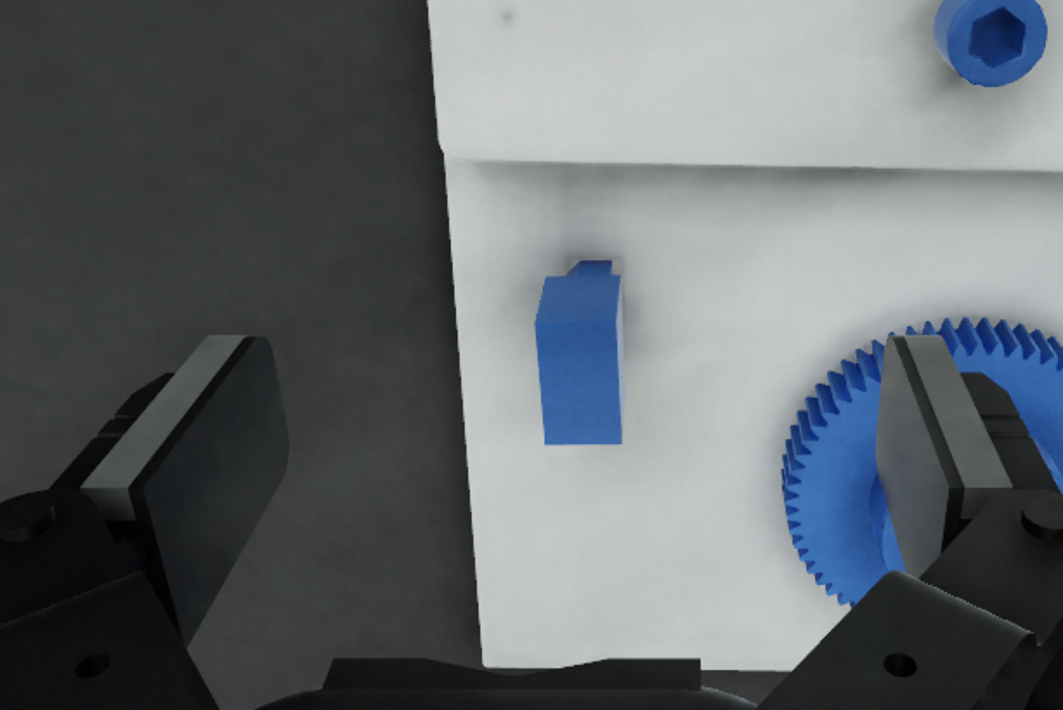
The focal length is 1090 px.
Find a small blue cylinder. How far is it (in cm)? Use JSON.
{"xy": [1001, 35], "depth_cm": 14.2}
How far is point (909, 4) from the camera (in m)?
0.15
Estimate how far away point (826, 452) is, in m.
0.19
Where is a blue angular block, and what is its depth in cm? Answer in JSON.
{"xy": [567, 384], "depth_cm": 16.2}
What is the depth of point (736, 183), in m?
0.18
